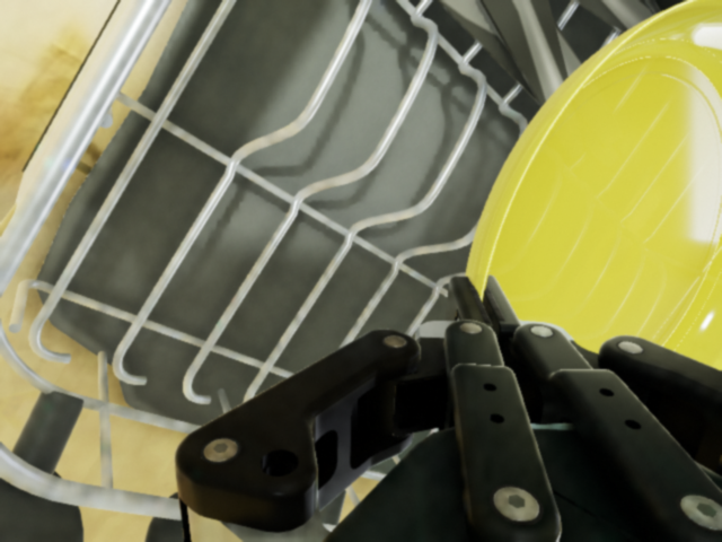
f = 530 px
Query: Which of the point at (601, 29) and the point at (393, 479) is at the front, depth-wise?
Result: The point at (393, 479)
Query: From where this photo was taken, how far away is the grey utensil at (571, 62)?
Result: 24.3cm
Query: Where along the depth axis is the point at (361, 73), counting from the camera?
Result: 24.3cm
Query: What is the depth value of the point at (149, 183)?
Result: 22.2cm
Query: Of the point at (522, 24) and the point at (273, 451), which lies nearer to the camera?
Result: The point at (273, 451)
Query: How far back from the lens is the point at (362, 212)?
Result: 27.3cm
